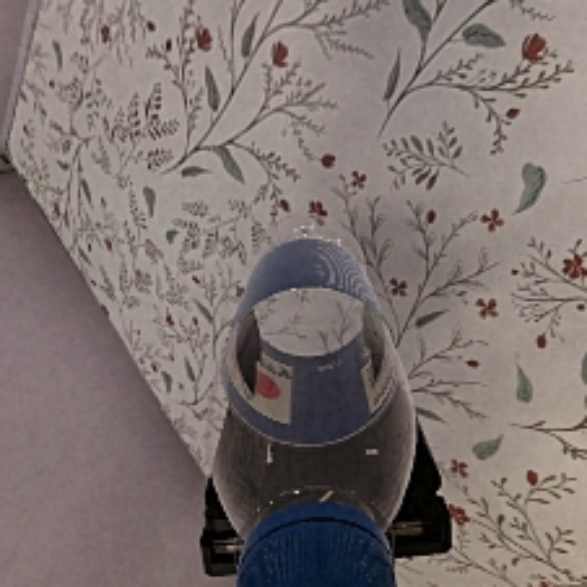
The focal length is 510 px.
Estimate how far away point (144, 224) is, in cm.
51.2
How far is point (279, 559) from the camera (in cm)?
8.8
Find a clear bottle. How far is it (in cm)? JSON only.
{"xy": [294, 409], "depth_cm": 11.6}
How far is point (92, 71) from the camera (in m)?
0.471
